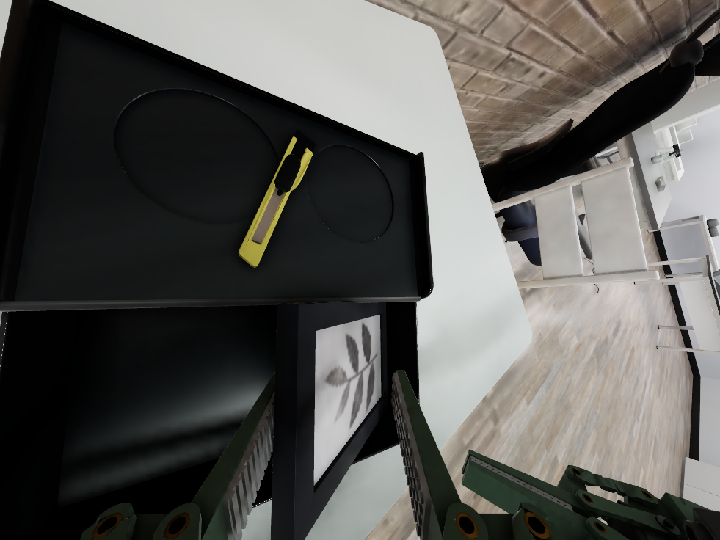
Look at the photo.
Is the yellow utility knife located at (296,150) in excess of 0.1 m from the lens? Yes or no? yes
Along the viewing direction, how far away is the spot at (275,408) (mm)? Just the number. 114
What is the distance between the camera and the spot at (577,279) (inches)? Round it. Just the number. 30
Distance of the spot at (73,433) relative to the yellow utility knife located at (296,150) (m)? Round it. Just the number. 0.22
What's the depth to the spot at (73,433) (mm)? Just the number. 136
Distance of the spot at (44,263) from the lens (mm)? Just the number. 98
